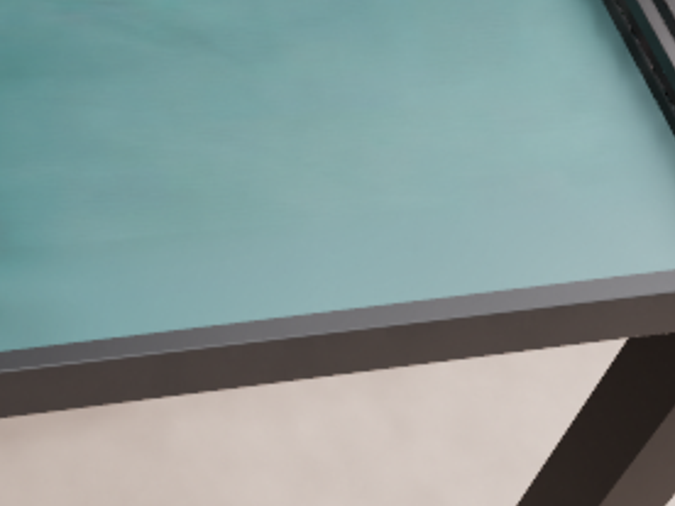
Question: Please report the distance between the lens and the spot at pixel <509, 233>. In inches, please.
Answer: 22.4

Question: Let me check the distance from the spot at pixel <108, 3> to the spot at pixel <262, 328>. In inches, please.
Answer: 6.1

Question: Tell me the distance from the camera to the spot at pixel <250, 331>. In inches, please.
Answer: 20.3

